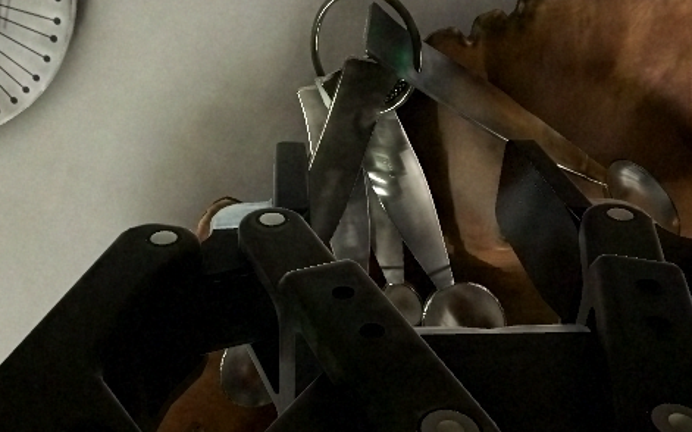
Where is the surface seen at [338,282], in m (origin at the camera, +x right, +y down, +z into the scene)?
(-0.001, 0.009, 0.097)

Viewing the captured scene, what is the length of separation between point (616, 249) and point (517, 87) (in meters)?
0.08

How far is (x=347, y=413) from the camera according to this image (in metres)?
0.08

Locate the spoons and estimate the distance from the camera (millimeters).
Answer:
(347, 210), 206 millimeters

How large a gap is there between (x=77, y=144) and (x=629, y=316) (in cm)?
19.4

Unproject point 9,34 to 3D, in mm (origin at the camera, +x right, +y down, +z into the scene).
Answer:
(-103, -56, 211)

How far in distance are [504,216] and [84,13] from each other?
0.476 ft

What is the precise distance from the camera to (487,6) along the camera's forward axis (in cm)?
22.6

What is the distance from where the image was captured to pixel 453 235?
0.22 m

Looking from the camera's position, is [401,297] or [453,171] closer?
[453,171]

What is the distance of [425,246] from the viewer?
0.21m

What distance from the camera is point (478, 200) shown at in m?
0.21

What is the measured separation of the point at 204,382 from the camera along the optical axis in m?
0.25

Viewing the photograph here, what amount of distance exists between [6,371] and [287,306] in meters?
0.04

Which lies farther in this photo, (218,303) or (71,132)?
(71,132)

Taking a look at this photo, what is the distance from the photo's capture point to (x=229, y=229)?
12.9cm

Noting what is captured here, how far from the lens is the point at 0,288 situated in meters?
0.25

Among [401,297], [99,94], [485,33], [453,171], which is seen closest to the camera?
[485,33]
